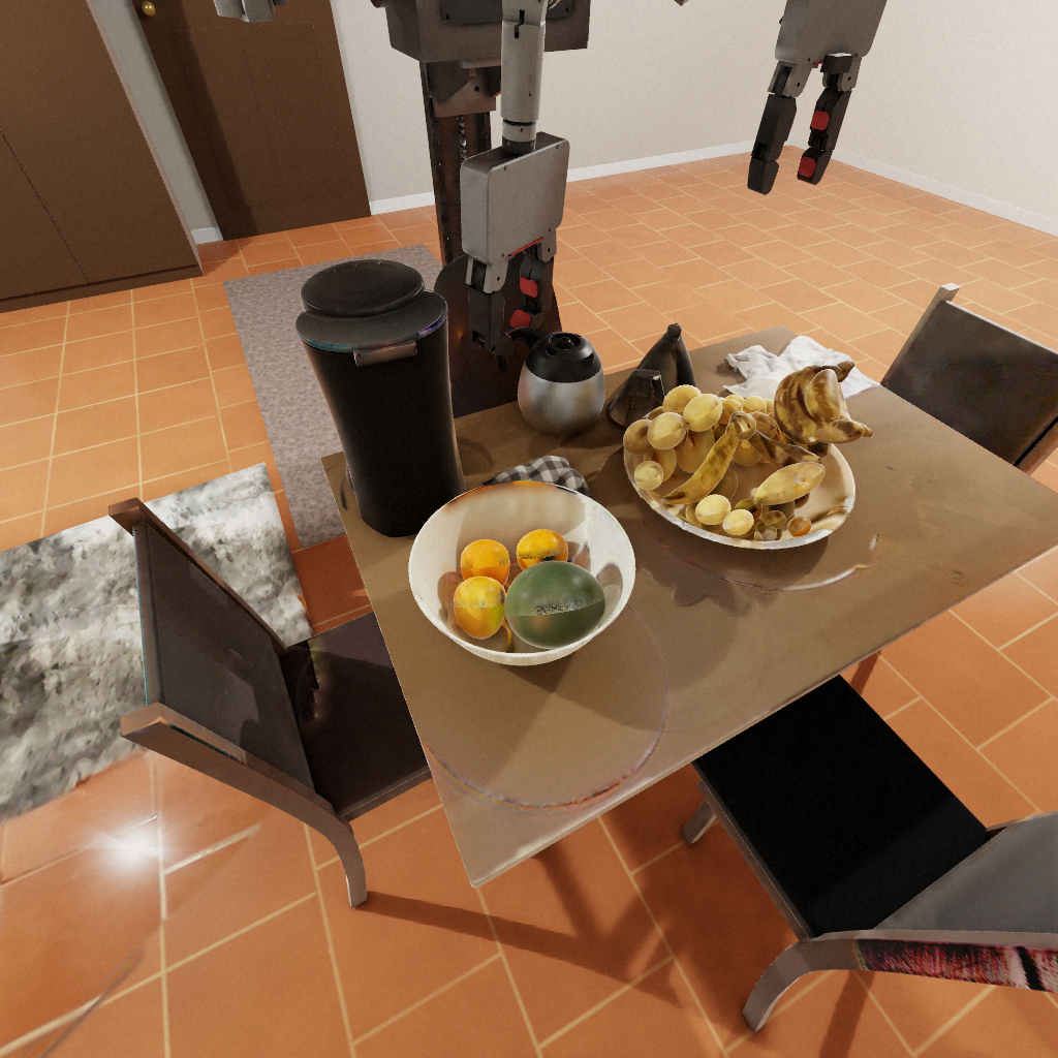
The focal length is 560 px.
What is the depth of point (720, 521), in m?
0.717
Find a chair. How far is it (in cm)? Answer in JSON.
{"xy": [301, 758], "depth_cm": 76.6}
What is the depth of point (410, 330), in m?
0.581
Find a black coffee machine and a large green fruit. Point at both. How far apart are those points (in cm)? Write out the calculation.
Black coffee machine: pixel (383, 403), depth ≈ 61.1 cm
Large green fruit: pixel (576, 600), depth ≈ 57.6 cm
Offset in the image plane ≈ 29.4 cm
Depth offset = 61.1 - 57.6 = 3.5 cm
Distance = √(offset in the image plane² + depth offset²) = √(29.4² + 3.5²) = 29.6 cm
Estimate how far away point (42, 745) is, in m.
1.273
